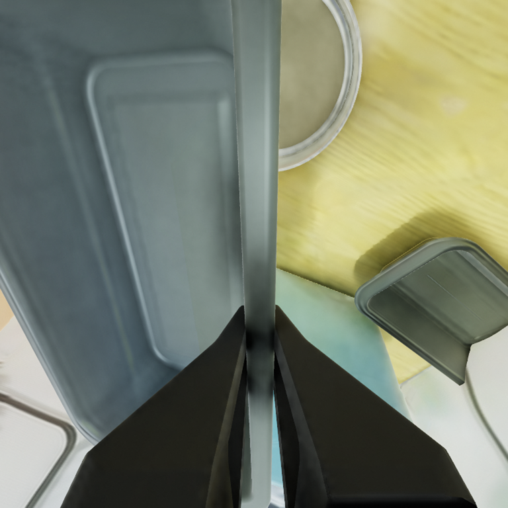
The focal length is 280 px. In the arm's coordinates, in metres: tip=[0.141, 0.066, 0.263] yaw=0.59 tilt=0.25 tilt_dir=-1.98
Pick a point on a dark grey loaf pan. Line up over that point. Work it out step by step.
Dark grey loaf pan: at (457, 288)
Where the gripper would land: (301, 153)
Error right in the picture ≈ 0.201 m
Error up in the picture ≈ -0.149 m
Picture right, in the arm's axes = (cos(yaw), sin(yaw)) = (cos(0.59), sin(0.59)) = (0.831, 0.556)
Picture up, in the arm's axes = (-sin(yaw), cos(yaw)) = (-0.556, 0.831)
Move = error right * picture right + error up * picture up = 0.201 * (0.831, 0.556) + (-0.149) * (-0.556, 0.831) = (0.250, -0.012) m
Target = tip + move = (0.141, 0.066) + (0.250, -0.012) = (0.391, 0.054) m
Length of the move = sqrt(0.250^2 + (-0.012)^2) = 0.250 m
Already lined up (within 0.02 m)? 0.250 >= 0.02, so no
